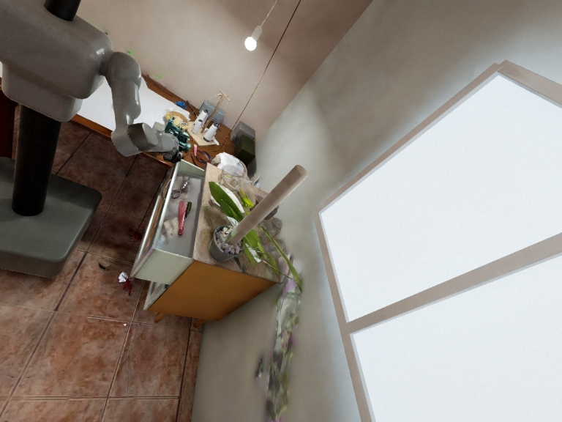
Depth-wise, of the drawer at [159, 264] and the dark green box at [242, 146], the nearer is the drawer.
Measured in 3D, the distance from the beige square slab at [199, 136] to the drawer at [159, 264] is 117.3 cm.
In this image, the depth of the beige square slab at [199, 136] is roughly 197.3 cm.
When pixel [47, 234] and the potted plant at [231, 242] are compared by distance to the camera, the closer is the potted plant at [231, 242].
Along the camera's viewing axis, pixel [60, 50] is 81.1 cm out.
